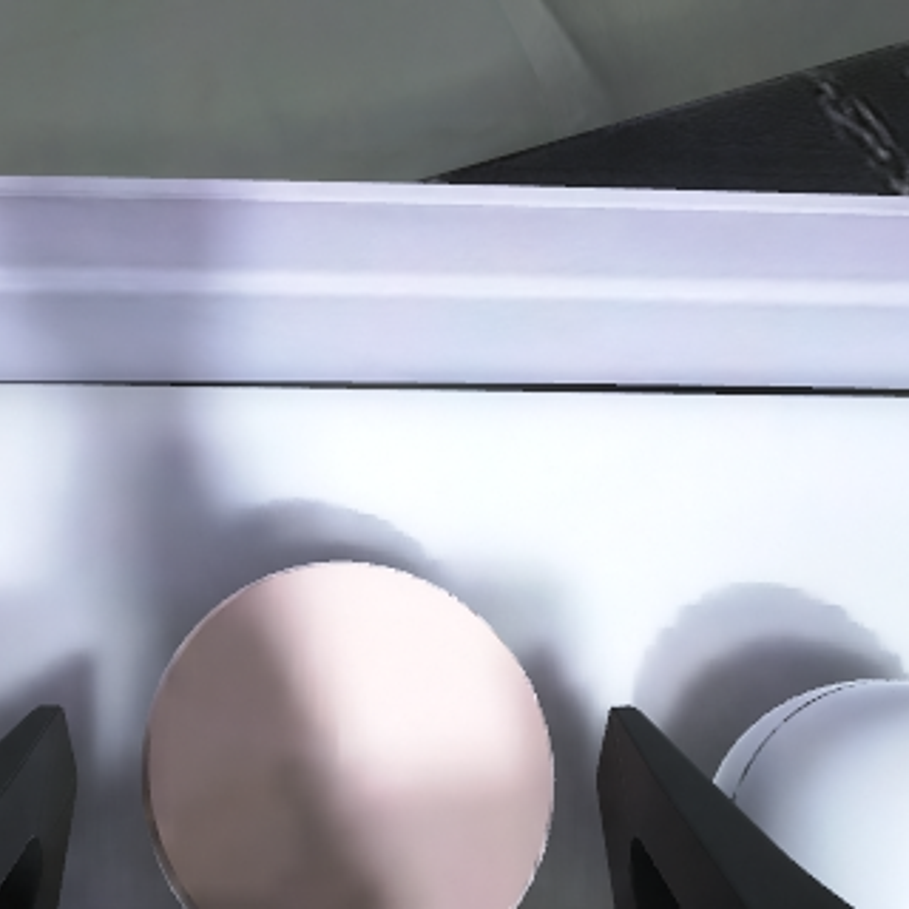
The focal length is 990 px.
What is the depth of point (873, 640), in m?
0.161
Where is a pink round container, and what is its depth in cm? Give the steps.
Position in the image: (268, 714)
Endpoints: (145, 735), (548, 735)
Size in the image = 548 - 145 = 403 px
Actual size: about 5.0 cm
Distance from the camera = focal length * actual size / size in the image = 990 * 5.0 / 403 = 12.3 cm
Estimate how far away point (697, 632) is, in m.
0.159
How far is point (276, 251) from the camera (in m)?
0.128
